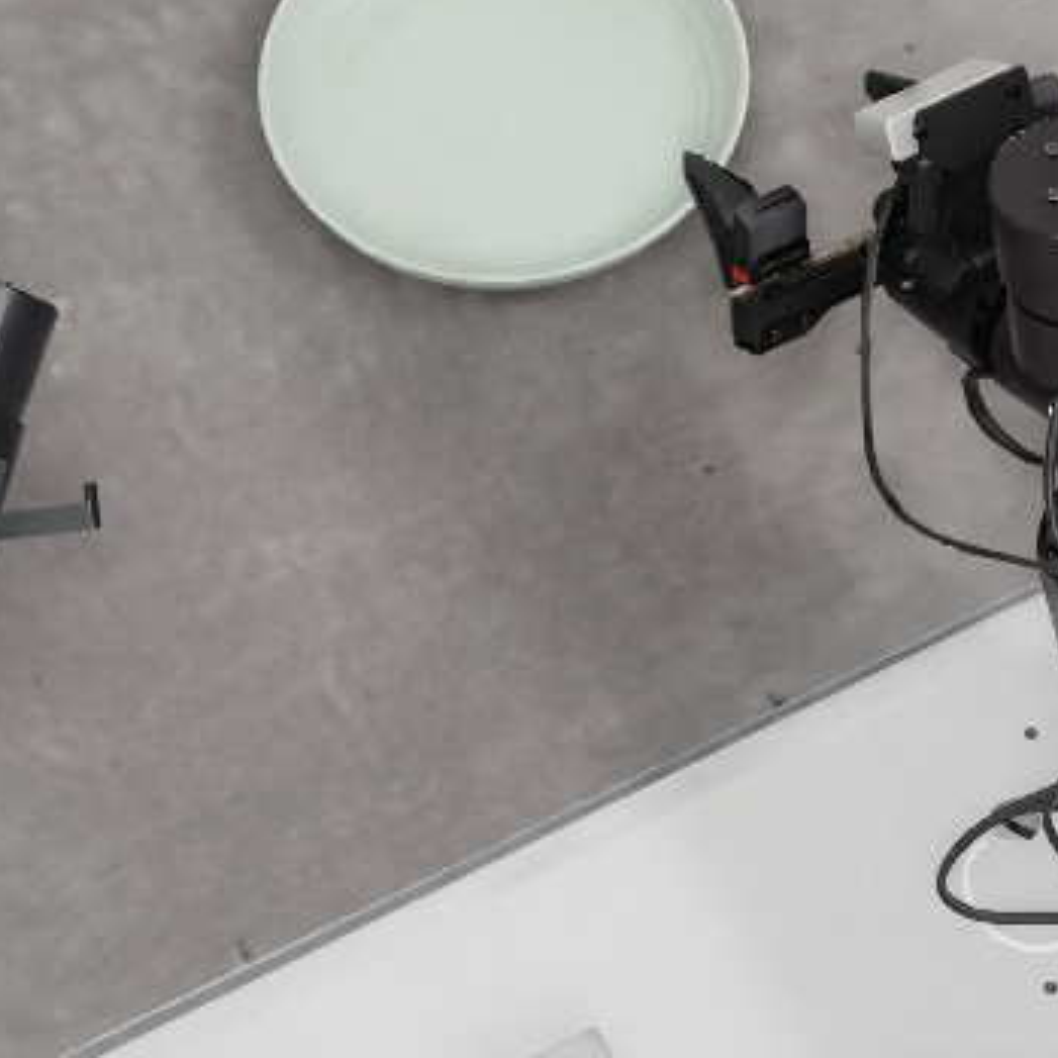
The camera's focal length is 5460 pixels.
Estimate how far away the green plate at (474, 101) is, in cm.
222.9
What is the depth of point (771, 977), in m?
2.00
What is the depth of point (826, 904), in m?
2.02
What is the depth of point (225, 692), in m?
2.09
